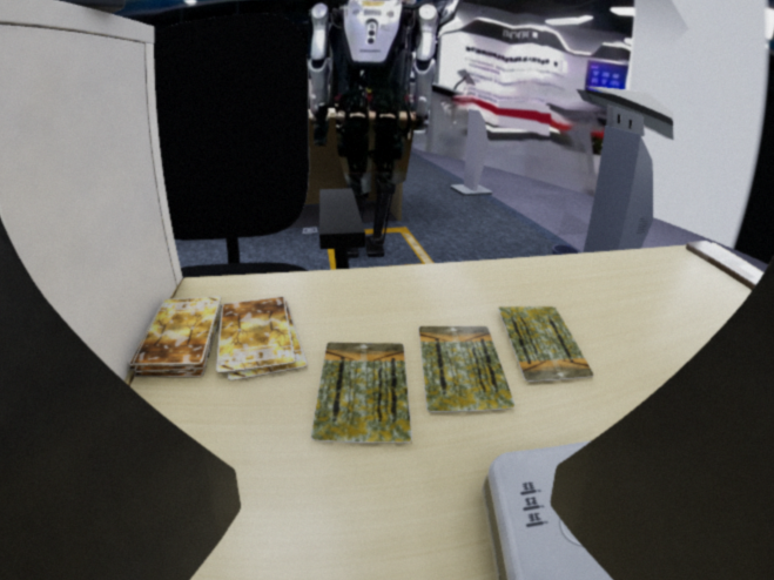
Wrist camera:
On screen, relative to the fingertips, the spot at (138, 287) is higher.
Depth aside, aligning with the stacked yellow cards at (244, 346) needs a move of 10.0cm to the left and 0.3cm up.
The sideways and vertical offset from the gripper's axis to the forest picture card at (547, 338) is 11.9cm to the right and 0.5cm up.
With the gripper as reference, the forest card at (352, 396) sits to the left.
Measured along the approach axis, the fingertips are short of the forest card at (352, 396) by 13.9cm.
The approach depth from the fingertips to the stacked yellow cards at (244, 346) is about 16.9cm.
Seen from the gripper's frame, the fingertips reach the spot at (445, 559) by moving 2.3cm to the right, 7.1cm down and 5.4cm forward.
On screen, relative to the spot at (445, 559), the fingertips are higher.
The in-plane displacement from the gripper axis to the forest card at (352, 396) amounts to 2.2cm to the left and 1.9cm down.
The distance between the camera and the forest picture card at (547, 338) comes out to 25.5cm.
